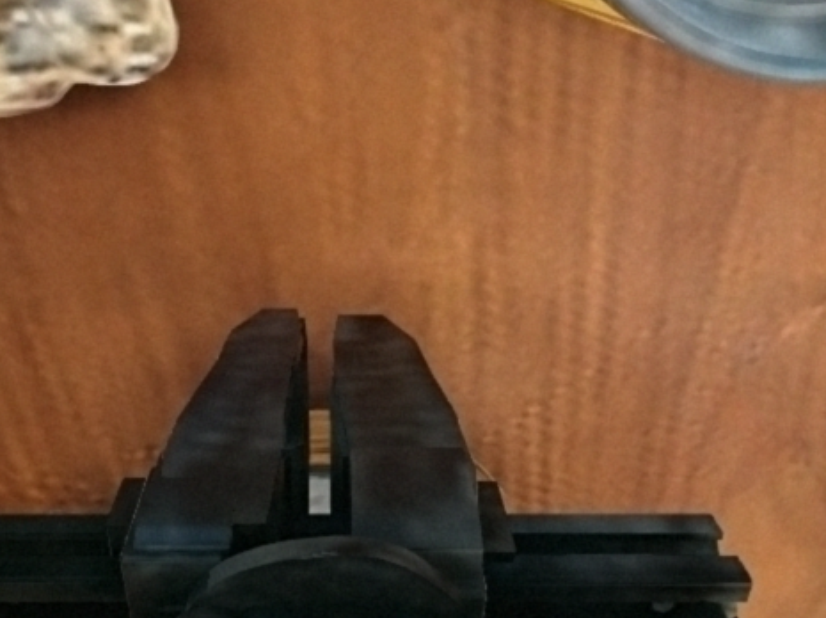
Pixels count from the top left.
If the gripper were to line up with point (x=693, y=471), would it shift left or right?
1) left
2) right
2) right
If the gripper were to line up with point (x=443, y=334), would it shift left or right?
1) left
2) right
2) right
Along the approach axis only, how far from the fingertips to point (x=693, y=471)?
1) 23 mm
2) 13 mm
1) 23 mm
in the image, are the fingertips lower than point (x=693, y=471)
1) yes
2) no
2) no
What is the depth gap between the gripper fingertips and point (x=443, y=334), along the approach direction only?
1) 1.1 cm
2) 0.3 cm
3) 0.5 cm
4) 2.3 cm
4) 2.3 cm
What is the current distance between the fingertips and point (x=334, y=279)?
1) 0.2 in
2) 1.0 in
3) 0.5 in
2) 1.0 in
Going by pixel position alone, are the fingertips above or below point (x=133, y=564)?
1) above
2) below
1) above
